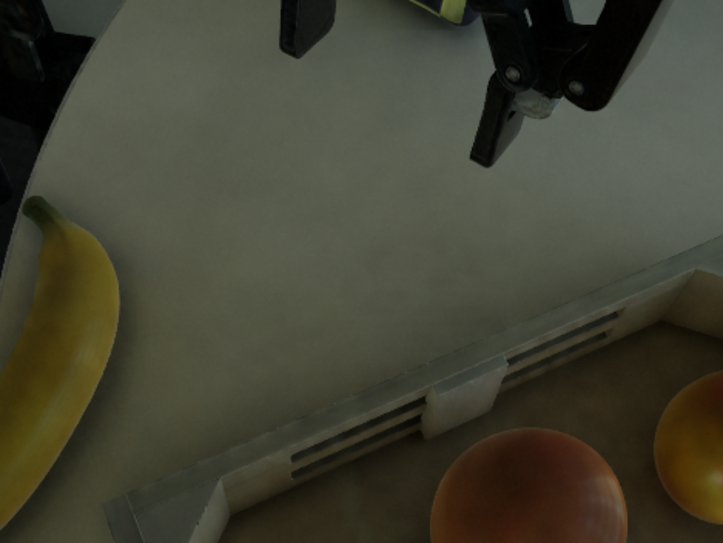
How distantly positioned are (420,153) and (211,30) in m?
0.126

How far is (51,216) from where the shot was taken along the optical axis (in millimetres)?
467

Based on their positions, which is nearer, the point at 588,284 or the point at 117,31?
the point at 588,284

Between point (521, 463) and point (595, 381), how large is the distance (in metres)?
0.106

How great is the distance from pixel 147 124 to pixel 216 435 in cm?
16.0

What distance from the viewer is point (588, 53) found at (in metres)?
0.267

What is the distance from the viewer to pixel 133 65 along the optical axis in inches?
21.17

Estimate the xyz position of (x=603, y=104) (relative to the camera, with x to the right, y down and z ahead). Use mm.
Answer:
(63, -43, 275)

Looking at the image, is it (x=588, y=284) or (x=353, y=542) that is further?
(x=588, y=284)

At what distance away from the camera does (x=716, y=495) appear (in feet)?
1.299

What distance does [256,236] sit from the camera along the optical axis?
49.5 cm

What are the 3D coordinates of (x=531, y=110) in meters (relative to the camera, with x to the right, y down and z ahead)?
(0.048, -0.045, 0.299)

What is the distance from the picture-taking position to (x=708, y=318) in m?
0.463

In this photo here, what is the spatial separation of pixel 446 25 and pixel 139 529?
0.305 meters

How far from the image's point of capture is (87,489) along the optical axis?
17.31 inches

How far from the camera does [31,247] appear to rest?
0.489 metres

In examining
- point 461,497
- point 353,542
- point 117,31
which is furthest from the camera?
point 117,31
